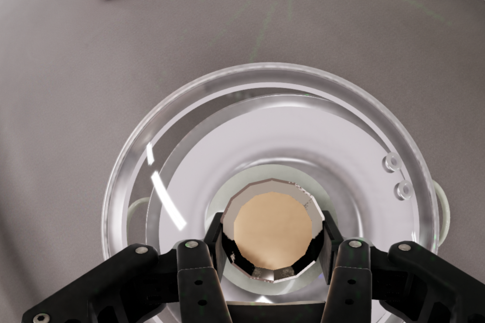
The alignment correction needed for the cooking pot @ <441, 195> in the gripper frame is 16 cm to the right and 2 cm down.
